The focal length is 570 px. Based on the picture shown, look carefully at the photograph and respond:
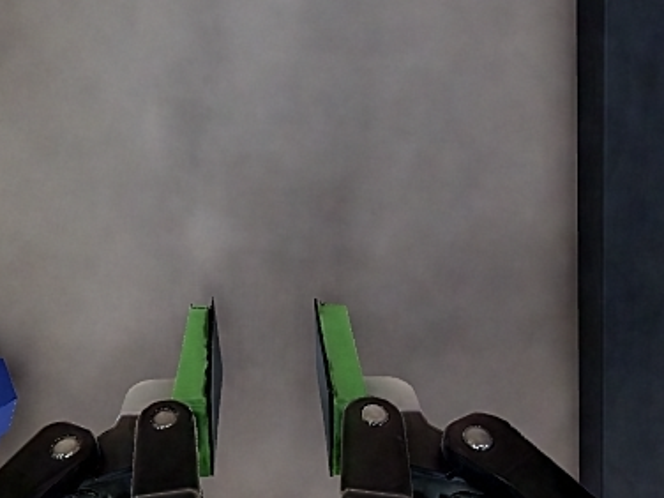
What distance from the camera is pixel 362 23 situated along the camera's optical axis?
0.522ft

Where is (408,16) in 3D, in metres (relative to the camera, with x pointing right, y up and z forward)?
(0.019, 0.065, 0.160)

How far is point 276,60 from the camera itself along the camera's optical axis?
15.9cm

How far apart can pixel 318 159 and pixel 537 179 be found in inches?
2.49

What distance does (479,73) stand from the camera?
0.548 ft

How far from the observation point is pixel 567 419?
20.3cm

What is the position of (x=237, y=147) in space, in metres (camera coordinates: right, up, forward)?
(-0.030, 0.031, 0.165)

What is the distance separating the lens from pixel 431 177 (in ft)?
0.572

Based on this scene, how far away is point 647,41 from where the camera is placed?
15.5 cm

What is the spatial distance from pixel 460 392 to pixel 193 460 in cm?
11.0

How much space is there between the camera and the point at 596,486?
0.197 m

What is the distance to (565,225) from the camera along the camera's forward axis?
0.183 m

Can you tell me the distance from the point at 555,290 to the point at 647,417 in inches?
1.64

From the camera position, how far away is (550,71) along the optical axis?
0.169 metres

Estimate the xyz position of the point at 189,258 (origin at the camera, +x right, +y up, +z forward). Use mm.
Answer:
(-46, -2, 173)
